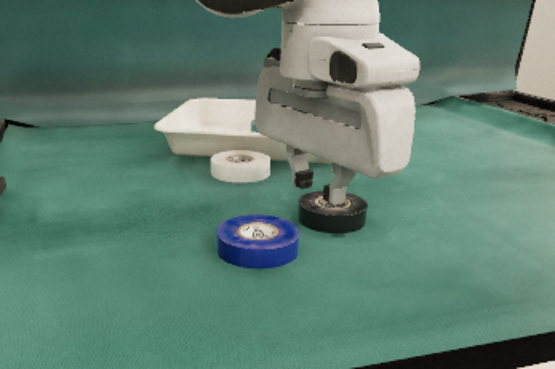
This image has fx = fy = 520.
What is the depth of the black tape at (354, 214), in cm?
51.3
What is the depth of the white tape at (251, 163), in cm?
65.2
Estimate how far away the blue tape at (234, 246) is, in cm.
45.7
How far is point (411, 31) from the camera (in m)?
1.013
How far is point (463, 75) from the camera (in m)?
1.081
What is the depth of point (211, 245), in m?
0.491
